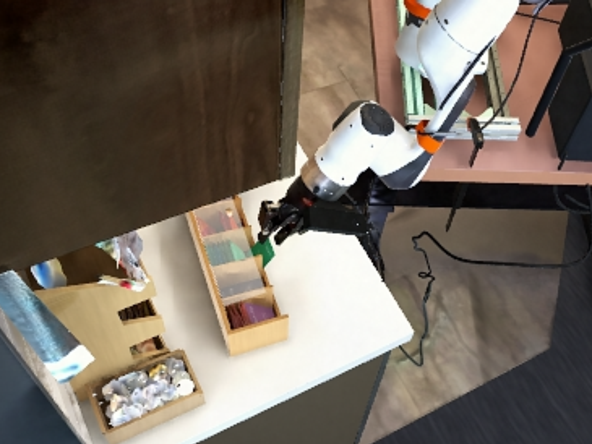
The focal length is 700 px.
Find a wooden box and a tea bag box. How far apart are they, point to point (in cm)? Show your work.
Wooden box: pixel (171, 410), depth ≈ 119.2 cm
Tea bag box: pixel (214, 230), depth ≈ 121.4 cm
Gap across the image ≈ 31.3 cm
Depth gap = 121.4 - 119.2 = 2.2 cm
Straight-line distance = sqrt(gap across the image^2 + depth gap^2) = sqrt(31.3^2 + 2.2^2) = 31.4 cm
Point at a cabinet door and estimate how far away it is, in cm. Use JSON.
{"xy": [291, 102], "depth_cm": 69.6}
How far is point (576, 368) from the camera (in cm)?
236.9
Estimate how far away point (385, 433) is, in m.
2.148
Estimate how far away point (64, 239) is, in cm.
68.1
